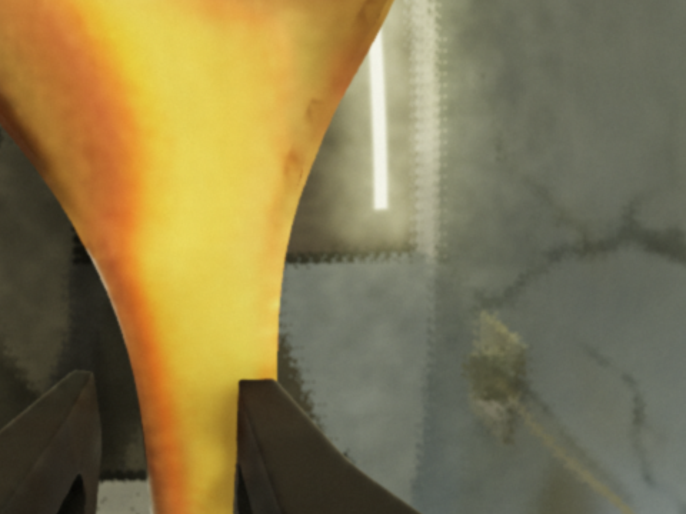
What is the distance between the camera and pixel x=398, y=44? I'd estimate 145 millimeters.
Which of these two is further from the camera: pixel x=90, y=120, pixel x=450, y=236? Pixel x=450, y=236 lies farther out.
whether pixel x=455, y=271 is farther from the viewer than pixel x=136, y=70 Yep.
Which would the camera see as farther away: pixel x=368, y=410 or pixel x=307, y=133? It's pixel x=368, y=410.
